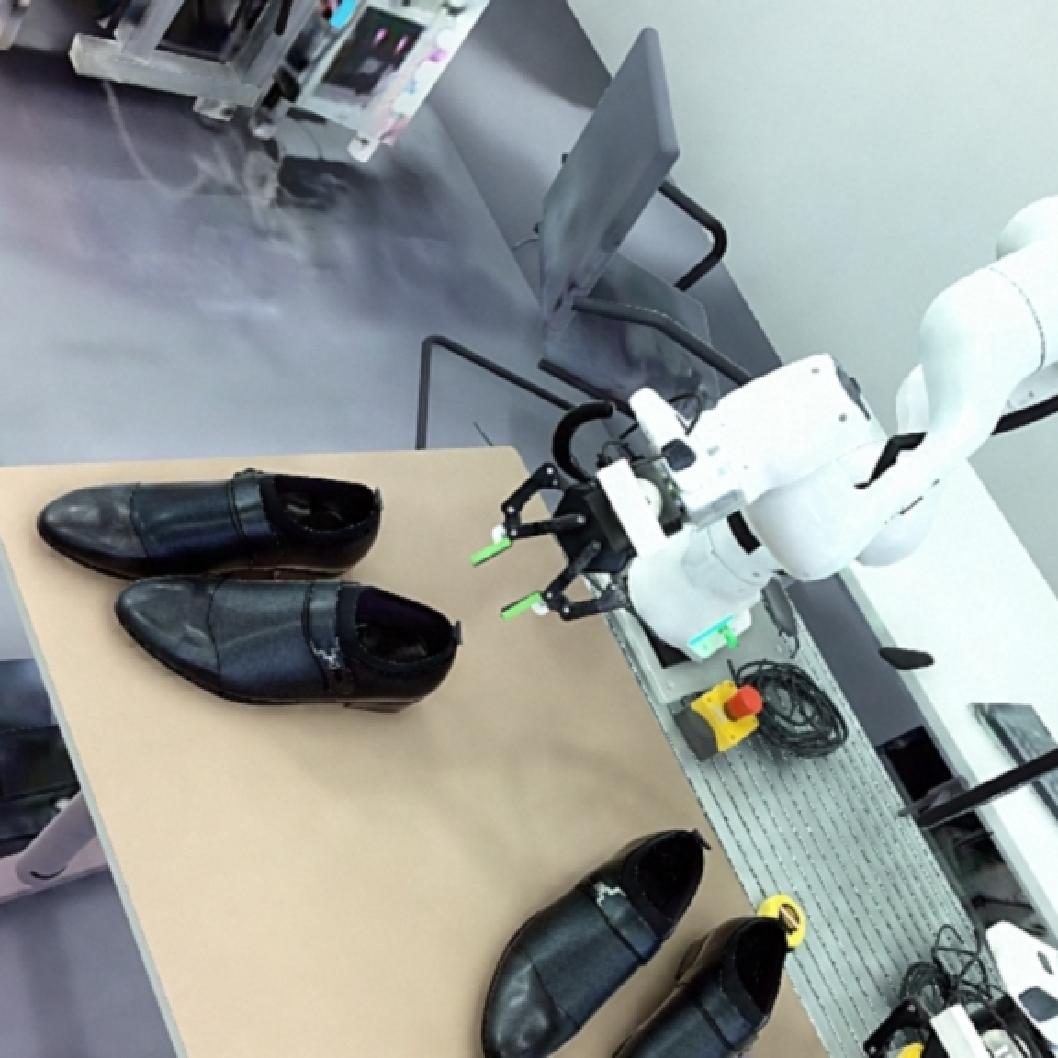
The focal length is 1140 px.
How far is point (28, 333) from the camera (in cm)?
208.5
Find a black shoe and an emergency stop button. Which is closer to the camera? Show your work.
Black shoe: at (555, 970), depth ≈ 93.7 cm
Emergency stop button: at (717, 726), depth ≈ 145.0 cm
Comparison: 93.7 < 145.0
Closer to the camera: black shoe
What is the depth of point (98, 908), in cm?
163.7
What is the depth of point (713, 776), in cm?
148.3
